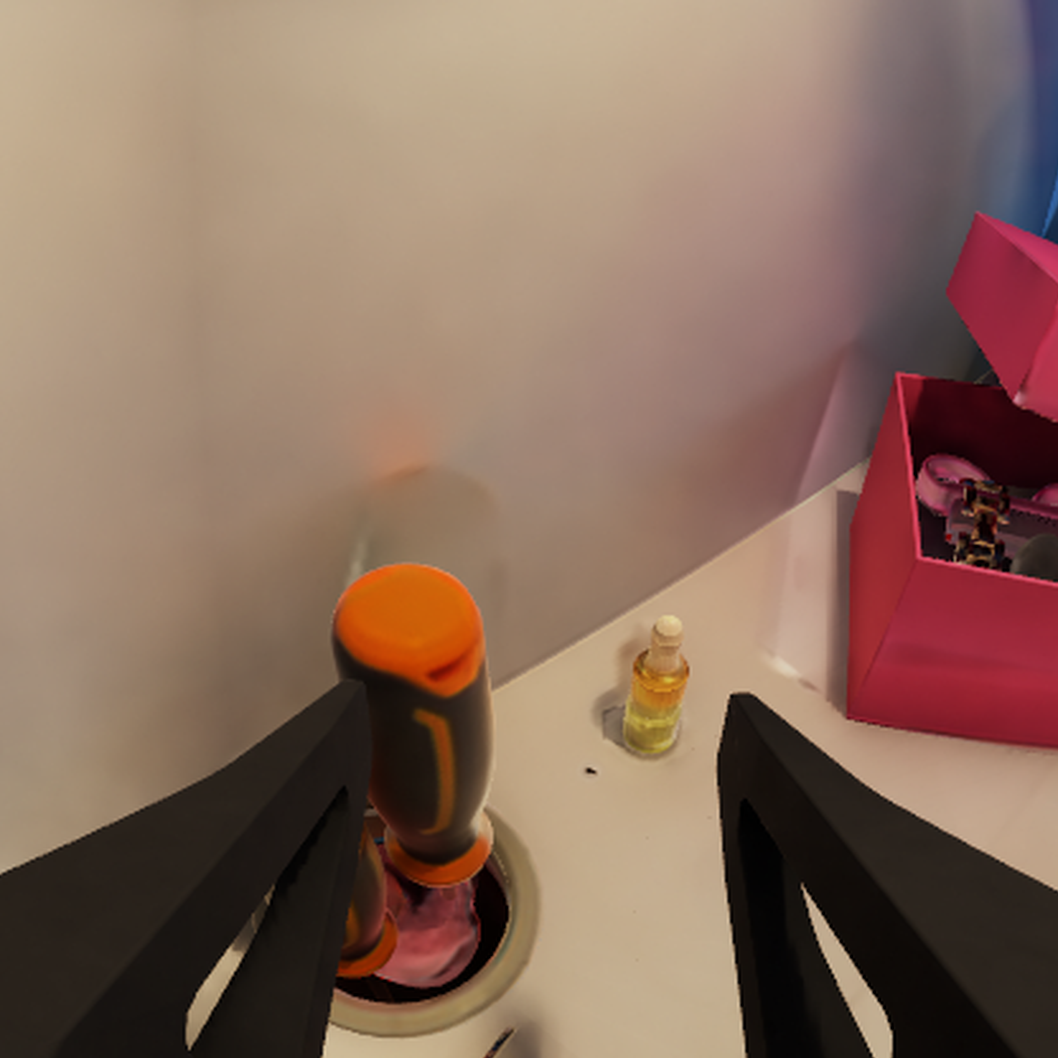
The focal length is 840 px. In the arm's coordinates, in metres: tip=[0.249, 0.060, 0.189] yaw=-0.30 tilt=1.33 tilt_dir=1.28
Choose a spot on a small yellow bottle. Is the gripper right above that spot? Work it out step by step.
Small yellow bottle: at (665, 695)
Where the gripper would land: (541, 968)
Error right in the image ~ 0.031 m
Error up in the image ~ 0.066 m
Image right, in the arm's axes = (cos(yaw), sin(yaw)) = (cos(-0.30), sin(-0.30)) = (0.955, -0.296)
Image up, in the arm's axes = (-sin(yaw), cos(yaw)) = (0.296, 0.955)
Move = error right * image right + error up * image up = 0.031 * (0.955, -0.296) + 0.066 * (0.296, 0.955) = (0.049, 0.054) m
New position = tip + move = (0.249, 0.060) + (0.049, 0.054) = (0.298, 0.114) m
Length of the move = sqrt(0.049**2 + 0.054**2) = 0.073 m
Lined up (within 0.02 m)? 0.073 >= 0.02, so no
